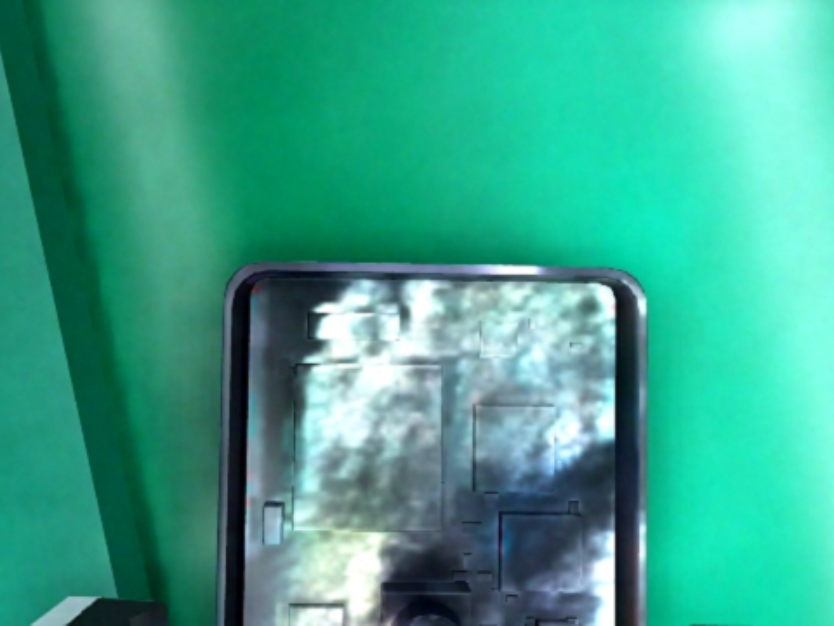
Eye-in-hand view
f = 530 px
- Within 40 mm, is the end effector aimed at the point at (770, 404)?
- No.
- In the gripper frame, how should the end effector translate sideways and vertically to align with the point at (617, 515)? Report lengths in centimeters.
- 3.9 cm right, then 1.4 cm up.
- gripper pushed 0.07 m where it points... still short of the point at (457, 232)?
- No.
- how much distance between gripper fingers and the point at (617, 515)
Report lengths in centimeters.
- roughly 4.7 cm
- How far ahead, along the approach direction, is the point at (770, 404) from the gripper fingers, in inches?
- 1.5 in forward.
